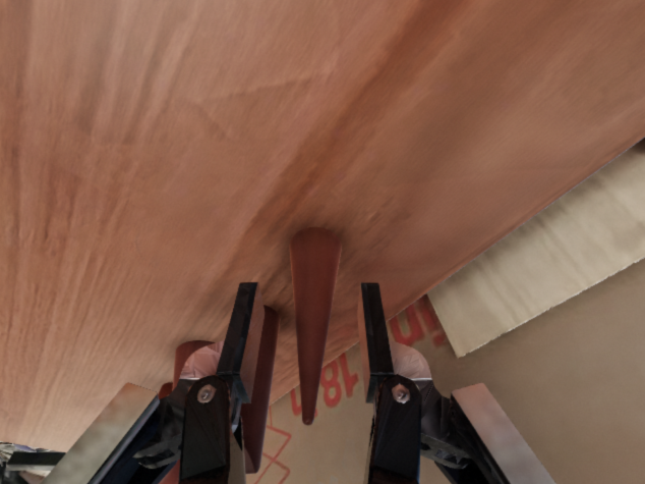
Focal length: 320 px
How much more must the gripper move forward for its fingers to be level with the spot at (113,41)? [meters] 0.027 metres
gripper pushed 0.01 metres where it points... still short of the spot at (98,292)? Reply YES or NO. YES
Please report the distance between the fingertips and the spot at (533,74). [meters] 0.111 metres
Which way should the end effector shift to line up with the spot at (113,41), left or right? Left
